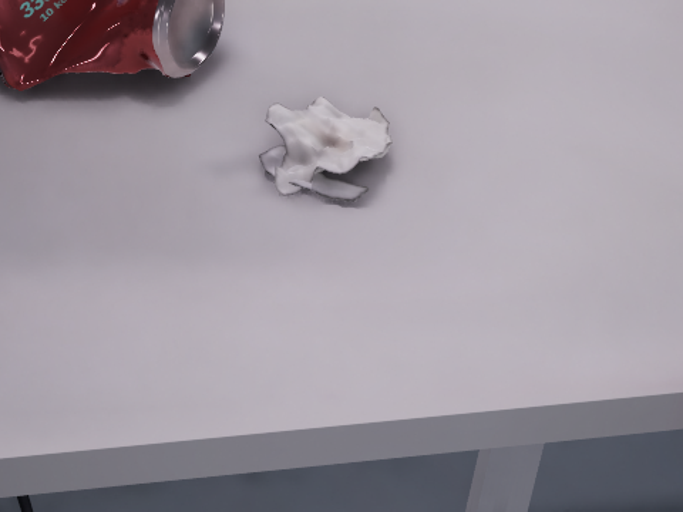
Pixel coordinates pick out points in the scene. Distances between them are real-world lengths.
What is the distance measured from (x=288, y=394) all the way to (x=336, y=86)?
21.3 centimetres

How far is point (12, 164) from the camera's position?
1.37 m

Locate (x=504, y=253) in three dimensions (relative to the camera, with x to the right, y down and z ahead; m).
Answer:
(0.076, -0.001, 1.365)

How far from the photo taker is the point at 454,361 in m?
1.31

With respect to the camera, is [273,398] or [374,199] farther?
[374,199]

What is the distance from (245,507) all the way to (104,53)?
0.88 meters

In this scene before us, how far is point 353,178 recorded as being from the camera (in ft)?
4.56

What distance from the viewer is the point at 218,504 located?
223.2cm

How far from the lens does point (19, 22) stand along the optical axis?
1.40 m

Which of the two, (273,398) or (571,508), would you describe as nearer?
(273,398)

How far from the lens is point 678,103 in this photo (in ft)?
4.79

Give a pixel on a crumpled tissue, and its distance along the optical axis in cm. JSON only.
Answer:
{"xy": [329, 138], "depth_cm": 139.2}

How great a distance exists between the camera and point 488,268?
4.451 ft

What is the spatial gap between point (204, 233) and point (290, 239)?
0.04 metres

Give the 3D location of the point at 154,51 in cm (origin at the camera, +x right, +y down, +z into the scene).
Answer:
(-8.9, -9.7, 139.3)

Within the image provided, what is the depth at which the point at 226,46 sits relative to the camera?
1450mm

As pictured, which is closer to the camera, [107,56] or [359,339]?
[359,339]

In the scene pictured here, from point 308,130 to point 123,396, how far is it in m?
0.18
